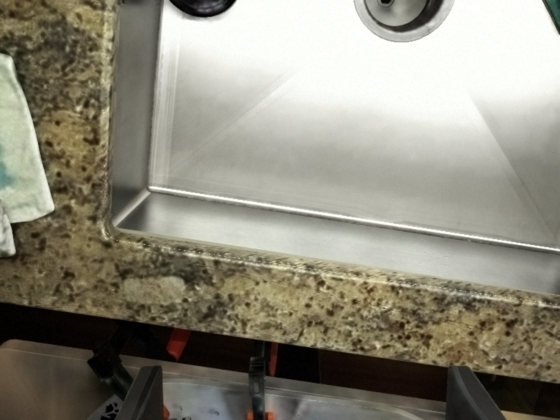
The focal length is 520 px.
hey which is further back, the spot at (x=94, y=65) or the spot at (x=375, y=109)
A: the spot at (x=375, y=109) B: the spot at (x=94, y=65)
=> A: the spot at (x=375, y=109)
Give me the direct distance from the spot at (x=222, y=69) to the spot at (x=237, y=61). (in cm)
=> 1.9 centimetres
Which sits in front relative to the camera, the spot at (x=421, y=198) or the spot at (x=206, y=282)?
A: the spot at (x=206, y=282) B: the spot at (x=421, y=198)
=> A: the spot at (x=206, y=282)
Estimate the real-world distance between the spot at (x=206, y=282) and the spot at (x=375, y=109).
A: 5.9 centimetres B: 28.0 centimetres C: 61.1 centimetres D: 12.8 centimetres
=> B: 28.0 centimetres
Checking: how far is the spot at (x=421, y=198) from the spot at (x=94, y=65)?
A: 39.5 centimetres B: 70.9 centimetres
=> A: 39.5 centimetres
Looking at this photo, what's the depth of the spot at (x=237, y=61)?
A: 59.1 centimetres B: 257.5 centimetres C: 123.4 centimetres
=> A: 59.1 centimetres
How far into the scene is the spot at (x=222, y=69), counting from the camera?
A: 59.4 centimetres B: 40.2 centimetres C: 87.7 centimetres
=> A: 59.4 centimetres
